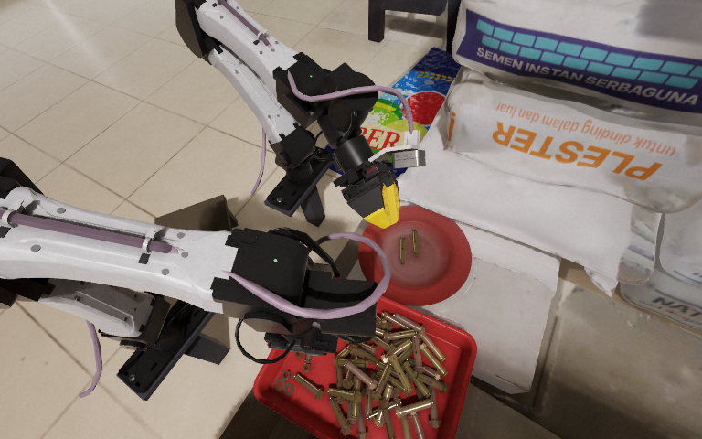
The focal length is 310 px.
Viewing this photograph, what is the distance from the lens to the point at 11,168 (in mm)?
243

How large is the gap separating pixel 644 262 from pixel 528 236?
175 millimetres

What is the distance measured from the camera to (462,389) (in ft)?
1.576

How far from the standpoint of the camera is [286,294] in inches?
10.41

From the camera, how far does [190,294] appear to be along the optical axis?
24.9cm

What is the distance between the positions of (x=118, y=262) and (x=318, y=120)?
0.343 metres

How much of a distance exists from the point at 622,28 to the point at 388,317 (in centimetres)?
49.9

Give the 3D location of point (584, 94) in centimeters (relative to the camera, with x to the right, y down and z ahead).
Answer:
(31.1, -16.6, 41.7)

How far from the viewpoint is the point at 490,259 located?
673 mm

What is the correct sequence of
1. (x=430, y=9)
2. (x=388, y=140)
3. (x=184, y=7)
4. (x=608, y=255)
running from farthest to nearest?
(x=430, y=9), (x=388, y=140), (x=608, y=255), (x=184, y=7)

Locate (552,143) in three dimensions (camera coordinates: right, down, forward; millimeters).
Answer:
(312, -118, 484)

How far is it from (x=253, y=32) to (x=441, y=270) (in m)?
0.522

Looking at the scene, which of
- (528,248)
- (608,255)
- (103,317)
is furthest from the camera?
(528,248)

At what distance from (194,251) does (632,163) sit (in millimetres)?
579

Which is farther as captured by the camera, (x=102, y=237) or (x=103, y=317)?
(x=103, y=317)

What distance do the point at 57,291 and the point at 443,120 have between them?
69.3 centimetres

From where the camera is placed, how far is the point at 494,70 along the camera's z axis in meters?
0.451

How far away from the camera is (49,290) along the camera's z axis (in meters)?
0.313

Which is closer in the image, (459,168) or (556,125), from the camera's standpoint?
(556,125)

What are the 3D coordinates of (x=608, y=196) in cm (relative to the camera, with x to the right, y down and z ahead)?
(44.7, -4.1, 54.4)

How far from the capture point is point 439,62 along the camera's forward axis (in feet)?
4.209

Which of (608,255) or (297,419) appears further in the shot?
(608,255)

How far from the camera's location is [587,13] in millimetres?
356
